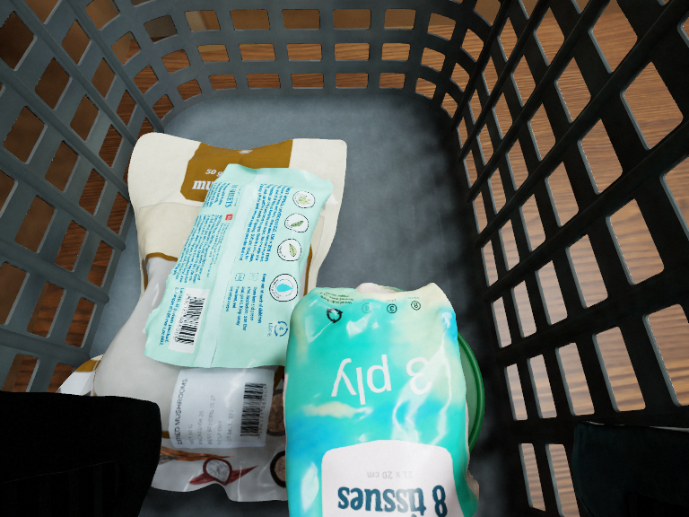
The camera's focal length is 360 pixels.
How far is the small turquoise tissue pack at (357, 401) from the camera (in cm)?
10.3
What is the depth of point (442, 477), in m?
0.095
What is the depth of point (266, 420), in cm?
17.0
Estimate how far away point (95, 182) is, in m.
0.312
